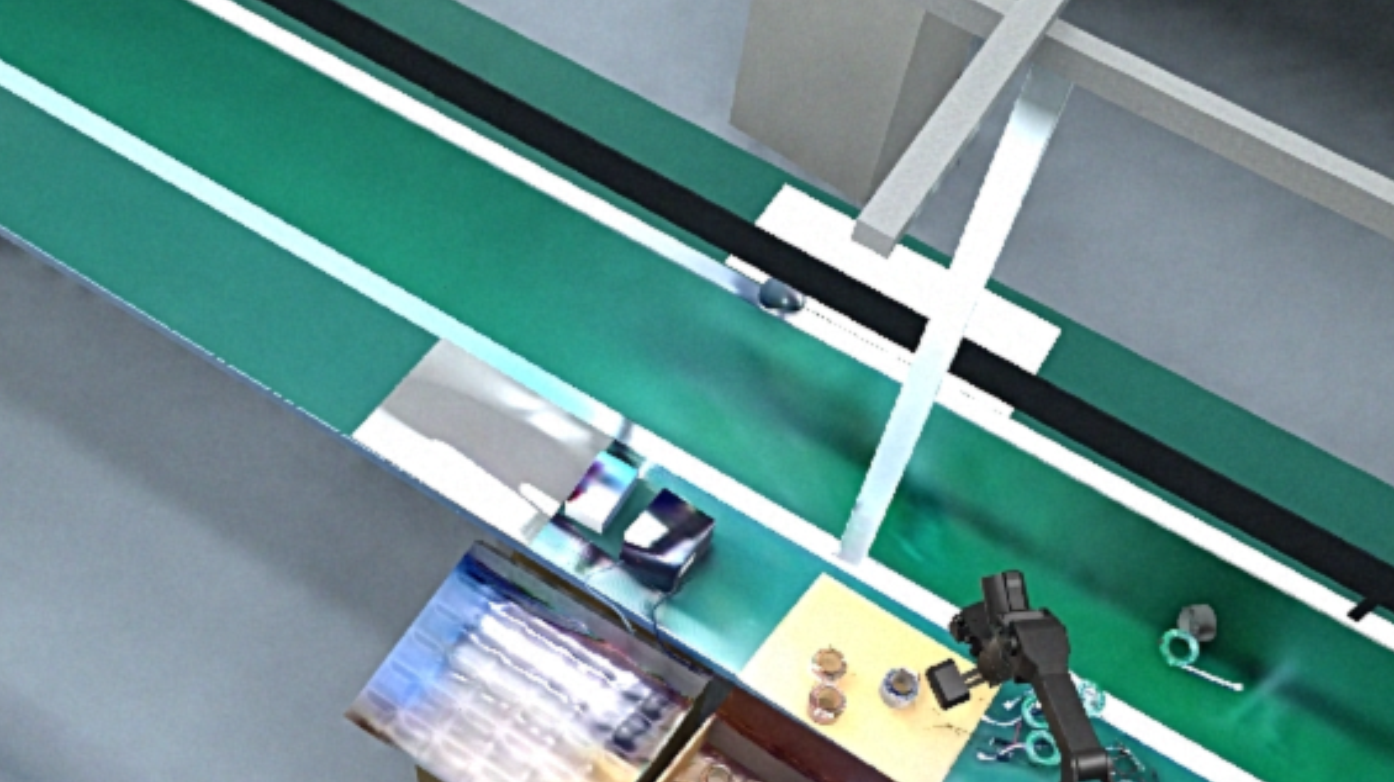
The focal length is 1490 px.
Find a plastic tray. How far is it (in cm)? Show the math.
Position in the image: (529, 704)
Edges: (414, 620), (643, 773)
Apparent size = √((643 − 414)² + (773 − 620)²) = 275 px
Physical size ≈ 44.7 cm
Depth = focal length × physical size ÷ apparent size = 1490 × 44.7 ÷ 275 = 242.2 cm
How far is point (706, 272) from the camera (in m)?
2.582
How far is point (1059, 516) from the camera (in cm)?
241.8
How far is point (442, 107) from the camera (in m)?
2.710
